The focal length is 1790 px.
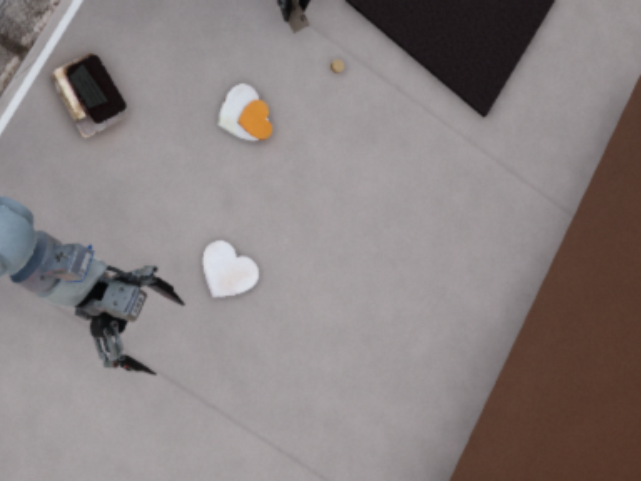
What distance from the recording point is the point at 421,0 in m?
2.860

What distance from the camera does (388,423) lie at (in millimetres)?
2714

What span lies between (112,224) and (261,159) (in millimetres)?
262

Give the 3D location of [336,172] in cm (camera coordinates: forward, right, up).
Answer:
(274.8, 2.4, 10.3)

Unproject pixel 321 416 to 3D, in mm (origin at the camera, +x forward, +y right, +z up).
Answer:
(2666, 1, -262)

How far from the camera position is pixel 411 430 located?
107.46 inches

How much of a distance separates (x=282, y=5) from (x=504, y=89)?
1.475ft

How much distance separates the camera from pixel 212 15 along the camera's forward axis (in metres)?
2.700

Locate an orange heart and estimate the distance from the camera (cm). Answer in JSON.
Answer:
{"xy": [252, 112], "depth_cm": 268.6}

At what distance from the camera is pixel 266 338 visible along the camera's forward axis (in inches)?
104.25

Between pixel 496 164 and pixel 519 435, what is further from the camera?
pixel 496 164

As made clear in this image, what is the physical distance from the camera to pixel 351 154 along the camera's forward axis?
2765 millimetres

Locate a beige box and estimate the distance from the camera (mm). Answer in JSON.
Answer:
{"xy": [69, 101], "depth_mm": 2552}

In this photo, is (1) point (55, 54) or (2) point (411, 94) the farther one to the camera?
(2) point (411, 94)

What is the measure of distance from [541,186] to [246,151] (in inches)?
20.58

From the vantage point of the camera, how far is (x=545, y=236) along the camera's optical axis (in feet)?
9.507

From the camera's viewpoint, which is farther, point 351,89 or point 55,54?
point 351,89

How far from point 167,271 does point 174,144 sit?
0.190 meters

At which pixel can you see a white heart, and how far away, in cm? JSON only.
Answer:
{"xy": [241, 276], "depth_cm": 263.7}

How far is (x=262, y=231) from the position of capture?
105.33 inches
